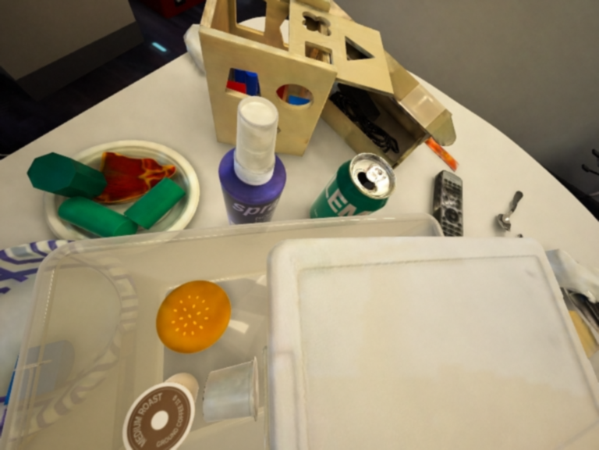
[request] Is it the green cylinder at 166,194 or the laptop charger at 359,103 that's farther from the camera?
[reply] the laptop charger
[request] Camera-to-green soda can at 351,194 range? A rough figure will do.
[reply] I'd estimate 20 cm.
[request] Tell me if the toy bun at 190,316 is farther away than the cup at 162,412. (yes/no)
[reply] yes
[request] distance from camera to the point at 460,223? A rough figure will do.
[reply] 35 cm.
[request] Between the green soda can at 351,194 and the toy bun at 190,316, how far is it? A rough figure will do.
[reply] ~20 cm
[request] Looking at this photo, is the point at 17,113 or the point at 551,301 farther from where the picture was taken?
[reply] The point at 17,113.
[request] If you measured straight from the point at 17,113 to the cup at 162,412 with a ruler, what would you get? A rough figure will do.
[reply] Just about 160 cm.
